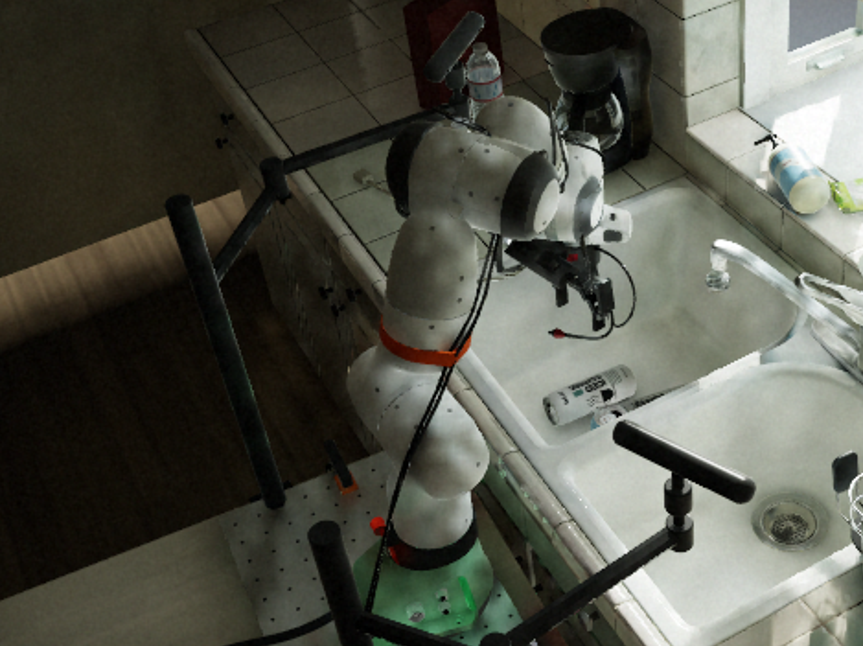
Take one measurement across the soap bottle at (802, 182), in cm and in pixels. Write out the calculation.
True size ≈ 12.7 cm
Edge pixels: (778, 146), (819, 209)
Size in the image = sqrt((819 - 778)^2 + (209 - 146)^2) = 75 px
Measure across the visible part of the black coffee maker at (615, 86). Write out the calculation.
True size ≈ 28.7 cm
Edge pixels: (577, 11), (648, 152)
Size in the image = sqrt((648 - 577)^2 + (152 - 11)^2) = 158 px
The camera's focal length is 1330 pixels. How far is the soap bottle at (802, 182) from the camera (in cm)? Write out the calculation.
Depth = focal length * true size / size in the image = 1330 * 12.7 / 75 = 225.2 cm
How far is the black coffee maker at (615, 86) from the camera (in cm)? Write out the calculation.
Depth = focal length * true size / size in the image = 1330 * 28.7 / 158 = 241.6 cm
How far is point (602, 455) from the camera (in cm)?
190.5
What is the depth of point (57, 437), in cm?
332.2
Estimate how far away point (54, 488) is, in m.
3.19
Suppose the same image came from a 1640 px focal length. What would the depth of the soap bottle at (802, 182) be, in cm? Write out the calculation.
Depth = focal length * true size / size in the image = 1640 * 12.7 / 75 = 277.7 cm
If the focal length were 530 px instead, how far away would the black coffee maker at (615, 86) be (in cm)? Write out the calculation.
Depth = focal length * true size / size in the image = 530 * 28.7 / 158 = 96.3 cm
